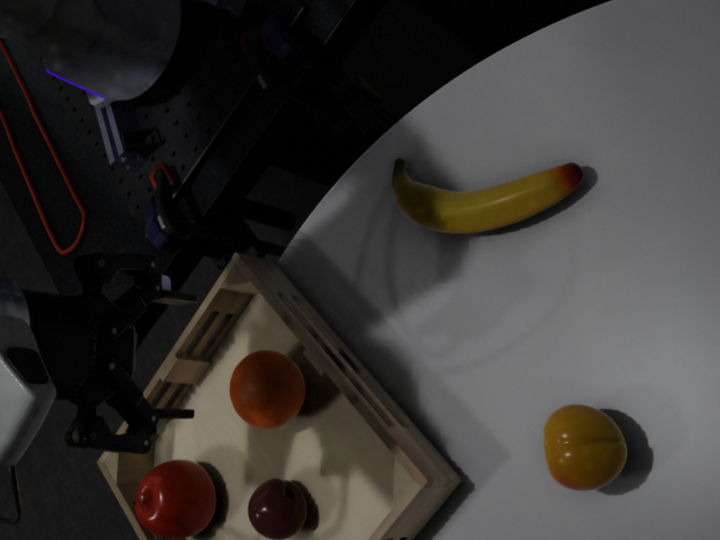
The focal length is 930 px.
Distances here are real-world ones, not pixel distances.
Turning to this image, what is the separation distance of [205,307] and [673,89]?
46.6 centimetres

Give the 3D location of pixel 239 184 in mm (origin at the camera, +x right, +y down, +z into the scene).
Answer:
(-130, -92, 988)

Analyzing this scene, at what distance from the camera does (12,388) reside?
548 mm

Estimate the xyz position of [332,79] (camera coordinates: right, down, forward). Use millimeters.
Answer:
(-28, -193, 935)

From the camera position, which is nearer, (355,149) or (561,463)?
(561,463)

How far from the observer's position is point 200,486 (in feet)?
2.91

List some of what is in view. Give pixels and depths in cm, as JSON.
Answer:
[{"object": "dark purple plum", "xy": [268, 501], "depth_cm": 81.8}, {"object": "yellow banana", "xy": [478, 202], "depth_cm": 74.9}, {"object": "large red fruit", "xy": [160, 495], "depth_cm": 86.8}, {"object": "yellow orange fruit", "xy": [581, 462], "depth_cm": 64.4}]

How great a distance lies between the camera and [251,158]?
3.190ft

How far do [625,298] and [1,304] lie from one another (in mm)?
444

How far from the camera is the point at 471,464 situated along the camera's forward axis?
75.9 cm

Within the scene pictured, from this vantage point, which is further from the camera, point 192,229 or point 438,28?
point 438,28

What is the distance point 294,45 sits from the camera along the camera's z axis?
34.66 inches

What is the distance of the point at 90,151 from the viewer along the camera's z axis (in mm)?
1139

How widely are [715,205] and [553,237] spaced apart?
0.12 meters

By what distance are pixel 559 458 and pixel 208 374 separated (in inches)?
16.60

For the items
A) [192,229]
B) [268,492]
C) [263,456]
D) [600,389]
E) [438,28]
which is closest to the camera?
[600,389]

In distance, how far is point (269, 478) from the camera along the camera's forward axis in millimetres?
881

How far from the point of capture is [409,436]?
2.522ft
